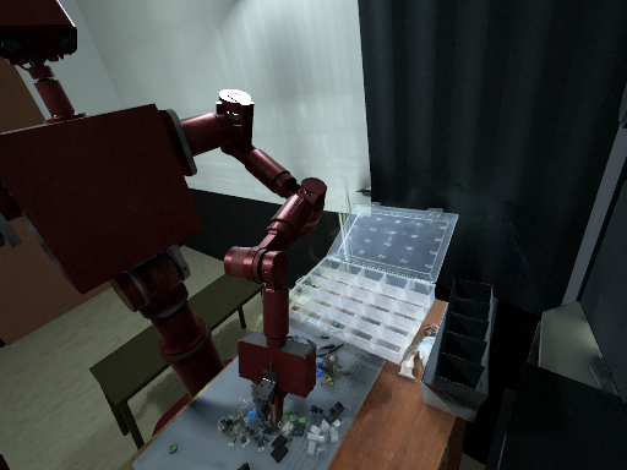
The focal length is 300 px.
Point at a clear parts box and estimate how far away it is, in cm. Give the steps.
Position in the image: (392, 260)
Endpoints: (330, 246), (434, 292)
Apparent size = √((434 - 330)² + (292 - 246)²) = 114 px
Physical size ≈ 34.4 cm
Distance = focal length × physical size / apparent size = 300 × 34.4 / 114 = 90.5 cm
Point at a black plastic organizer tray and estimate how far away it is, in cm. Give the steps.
Position in the image: (459, 355)
Endpoints: (434, 338), (489, 356)
Apparent size = √((489 - 434)² + (356 - 338)²) = 58 px
Physical size ≈ 10.6 cm
Distance = focal length × physical size / apparent size = 300 × 10.6 / 58 = 54.8 cm
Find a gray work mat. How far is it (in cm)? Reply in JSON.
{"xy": [225, 394], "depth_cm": 63.8}
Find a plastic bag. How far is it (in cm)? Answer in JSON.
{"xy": [408, 367], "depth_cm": 60.6}
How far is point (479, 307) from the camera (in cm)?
63.5
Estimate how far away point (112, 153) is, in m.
0.577
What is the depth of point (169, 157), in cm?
66.3
